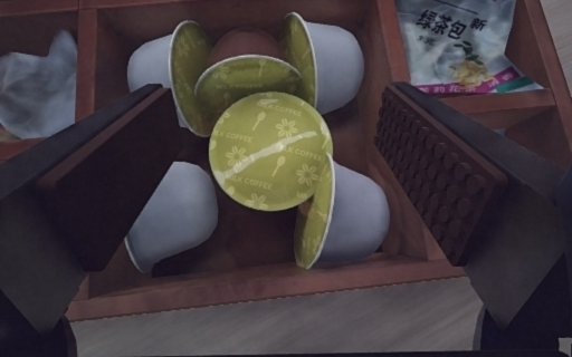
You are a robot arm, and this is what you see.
Q: Is the distance from the camera to point <425, 185> smaller than the distance from the camera to point <385, 20>?
A: yep
Q: At what distance from the camera does the green topped coffee capsule at pixel <293, 140> appear? Give it in metres. Digits only.
A: 0.121
Q: How far does point <274, 109> lie from the point of view of this shot? Give it in metres. Digits only.
A: 0.124
